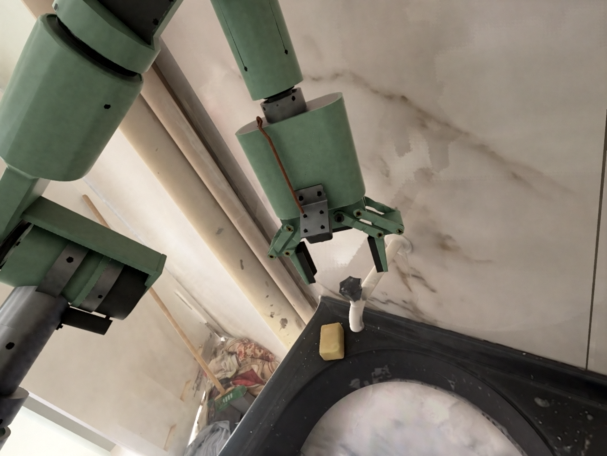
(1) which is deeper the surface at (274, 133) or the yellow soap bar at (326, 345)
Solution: It would be the yellow soap bar at (326, 345).
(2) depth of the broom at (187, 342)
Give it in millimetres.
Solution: I'd estimate 1508 mm.
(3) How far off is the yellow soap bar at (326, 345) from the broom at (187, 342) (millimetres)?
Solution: It's about 1122 mm.
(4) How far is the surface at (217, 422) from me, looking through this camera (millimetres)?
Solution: Roughly 1490 mm from the viewpoint.
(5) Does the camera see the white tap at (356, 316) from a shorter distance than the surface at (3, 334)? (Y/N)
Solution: N
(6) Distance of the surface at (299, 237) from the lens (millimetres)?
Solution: 320 mm, roughly.
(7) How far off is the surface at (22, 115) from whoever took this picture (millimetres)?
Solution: Estimated at 189 mm.
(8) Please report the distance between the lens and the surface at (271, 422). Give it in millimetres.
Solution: I'd estimate 593 mm.
